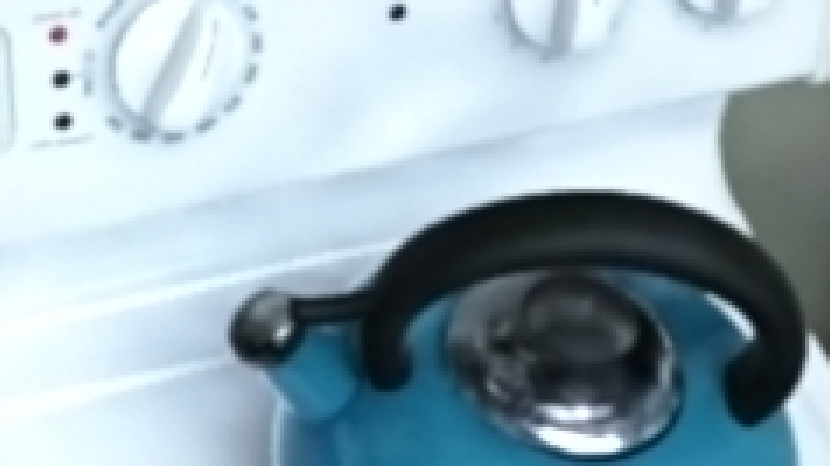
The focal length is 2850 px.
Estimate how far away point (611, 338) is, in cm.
101.5
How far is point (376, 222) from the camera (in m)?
1.220
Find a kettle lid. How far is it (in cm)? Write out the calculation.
Position in the image: (506, 348)
Edges: (452, 362), (682, 362)
Size in the image = 682 - 452 = 230 px
Physical size: about 8.6 cm
Depth = focal length * physical size / size in the image = 2850 * 8.6 / 230 = 106.6 cm
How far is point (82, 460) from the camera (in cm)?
113.9
